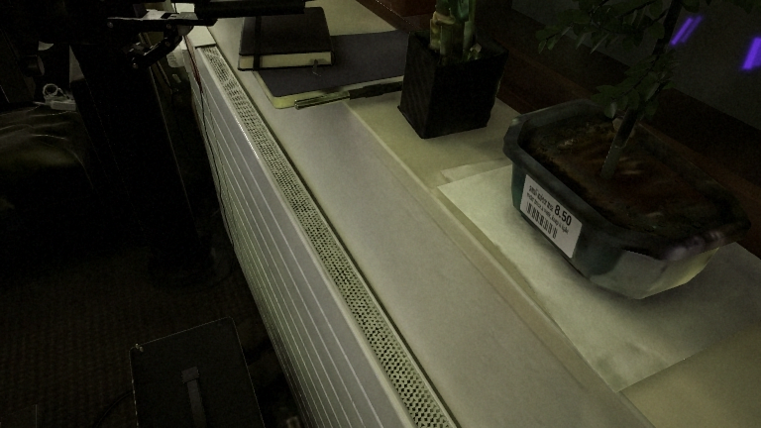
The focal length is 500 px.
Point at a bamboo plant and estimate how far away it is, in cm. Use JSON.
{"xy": [463, 96], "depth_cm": 40.7}
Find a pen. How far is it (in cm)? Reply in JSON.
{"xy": [363, 93], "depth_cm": 46.6}
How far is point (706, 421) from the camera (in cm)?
23.2
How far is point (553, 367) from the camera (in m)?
0.284
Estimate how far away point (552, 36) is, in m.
0.285
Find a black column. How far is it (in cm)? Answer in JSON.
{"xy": [118, 94], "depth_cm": 133.0}
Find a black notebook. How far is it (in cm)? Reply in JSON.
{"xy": [258, 53], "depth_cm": 48.6}
